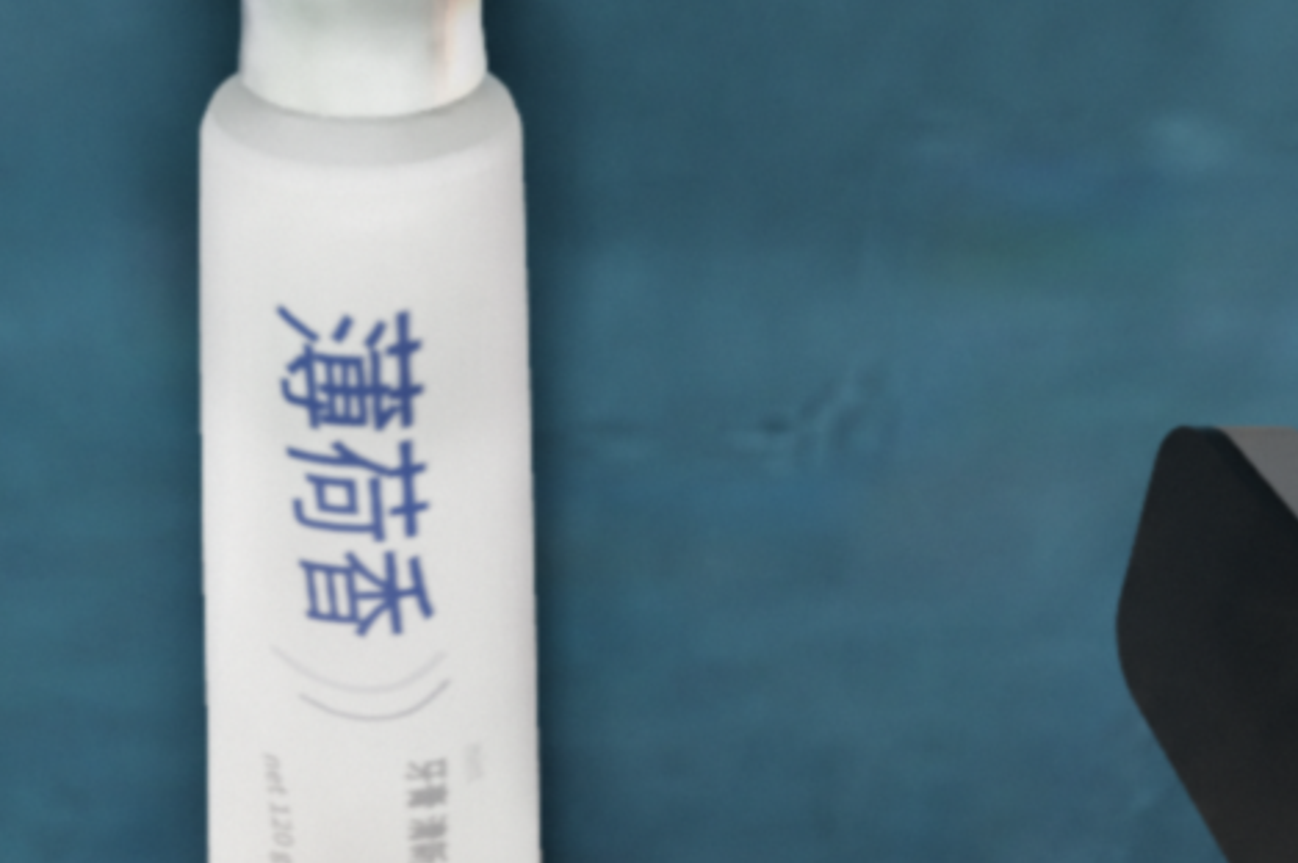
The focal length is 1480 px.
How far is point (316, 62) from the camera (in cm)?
14.5
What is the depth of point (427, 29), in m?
0.145
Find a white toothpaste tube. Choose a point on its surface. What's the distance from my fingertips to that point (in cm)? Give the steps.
Where the fingertips would meet: pixel (523, 483), depth ≈ 10.8 cm
White toothpaste tube: pixel (336, 648), depth ≈ 17.8 cm
Ahead = object depth - fingertip depth = 17.8 - 10.8 = 7.0 cm
Right of the fingertips ≈ -1.9 cm
Down from the fingertips ≈ 3.1 cm
Distance = √(ahead² + right² + down²) = √(7.0² + (-1.9)² + 3.1²) = 7.9 cm
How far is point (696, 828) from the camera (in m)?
0.227
